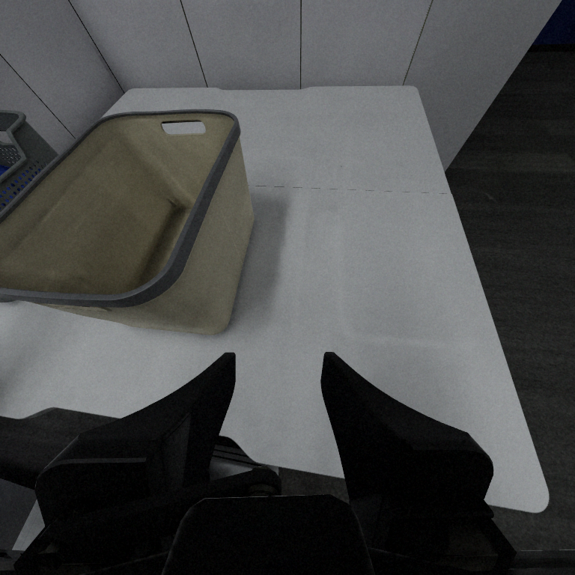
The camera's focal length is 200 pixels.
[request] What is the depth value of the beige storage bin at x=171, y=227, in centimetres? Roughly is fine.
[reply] 50 centimetres
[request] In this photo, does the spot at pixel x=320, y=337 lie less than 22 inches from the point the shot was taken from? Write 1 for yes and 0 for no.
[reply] 1
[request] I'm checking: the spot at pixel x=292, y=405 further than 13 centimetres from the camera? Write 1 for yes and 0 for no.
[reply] 1
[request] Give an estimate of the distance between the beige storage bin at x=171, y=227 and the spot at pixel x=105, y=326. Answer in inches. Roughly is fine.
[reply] 10 inches
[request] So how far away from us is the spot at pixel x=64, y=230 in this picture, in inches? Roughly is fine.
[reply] 12 inches
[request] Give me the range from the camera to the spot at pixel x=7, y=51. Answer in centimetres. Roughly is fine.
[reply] 56 centimetres
